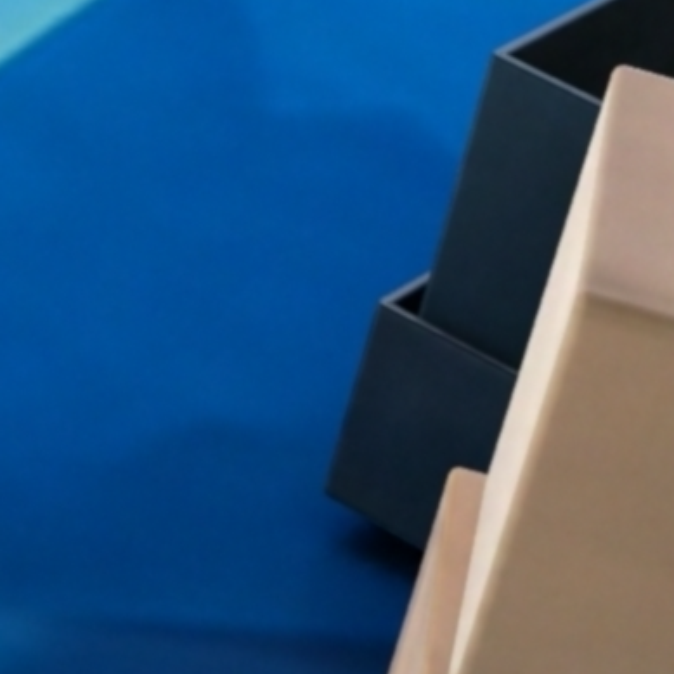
How much further away from here is the spot at (345, 231) than the spot at (475, 468), in metres? Roughly is fine. Answer in JSON. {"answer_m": 0.10}
The spot at (345, 231) to the spot at (615, 487), how far, in metres? Roughly is fine. Answer in JSON. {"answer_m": 0.25}
Tell me the distance from the camera to the spot at (253, 47). (Unit: metres) Roughly is fine. Answer in JSON. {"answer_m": 0.78}
Which is more close to camera, the spot at (330, 253) or the spot at (517, 129)? Answer in JSON. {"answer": "spot at (517, 129)"}
the depth at the spot at (615, 487), in metres? Roughly is fine. Answer in JSON. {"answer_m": 0.48}
Checking: how far is the spot at (139, 408) from my camera right now, in metres? Roughly is fine. Answer in JSON. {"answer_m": 0.67}
